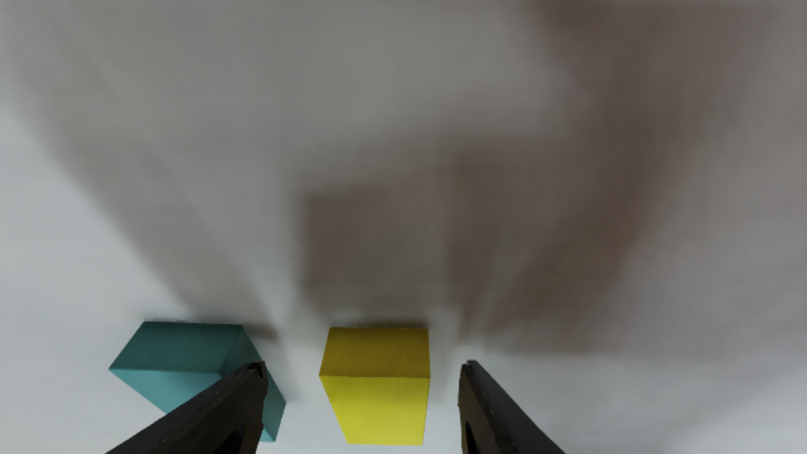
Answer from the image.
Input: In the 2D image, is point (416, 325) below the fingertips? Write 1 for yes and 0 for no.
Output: 0
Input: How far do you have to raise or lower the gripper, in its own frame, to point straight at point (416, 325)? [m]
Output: up by 0.012
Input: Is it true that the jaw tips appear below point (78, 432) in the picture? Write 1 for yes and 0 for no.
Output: 0
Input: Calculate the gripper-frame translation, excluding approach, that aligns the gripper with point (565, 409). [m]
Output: right by 0.079 / down by 0.047
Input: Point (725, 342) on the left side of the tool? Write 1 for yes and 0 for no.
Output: 0
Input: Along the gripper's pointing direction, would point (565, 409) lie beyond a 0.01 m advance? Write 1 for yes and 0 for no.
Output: 1
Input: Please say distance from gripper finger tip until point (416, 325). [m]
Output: 0.021
